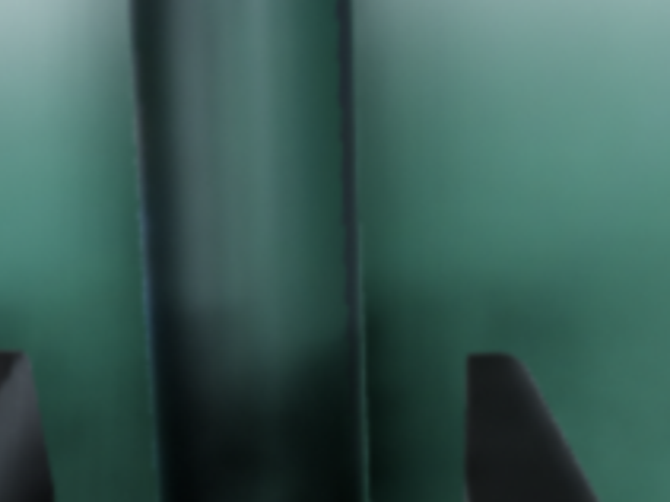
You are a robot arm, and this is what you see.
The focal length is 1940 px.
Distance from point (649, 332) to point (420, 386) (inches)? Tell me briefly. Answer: About 0.6 inches apart.
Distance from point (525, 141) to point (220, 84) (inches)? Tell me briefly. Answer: About 1.0 inches apart.
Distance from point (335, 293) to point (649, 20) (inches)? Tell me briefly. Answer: About 1.1 inches apart.
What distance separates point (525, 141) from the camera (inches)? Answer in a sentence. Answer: I'd estimate 5.1 inches.
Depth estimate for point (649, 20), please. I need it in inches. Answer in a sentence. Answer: It's about 5.0 inches away.
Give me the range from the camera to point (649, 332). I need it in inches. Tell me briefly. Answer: 5.2 inches.
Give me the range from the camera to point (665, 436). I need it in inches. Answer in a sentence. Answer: Point (665, 436) sits about 5.3 inches away.
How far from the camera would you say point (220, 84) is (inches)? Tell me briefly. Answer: Maybe 4.5 inches.
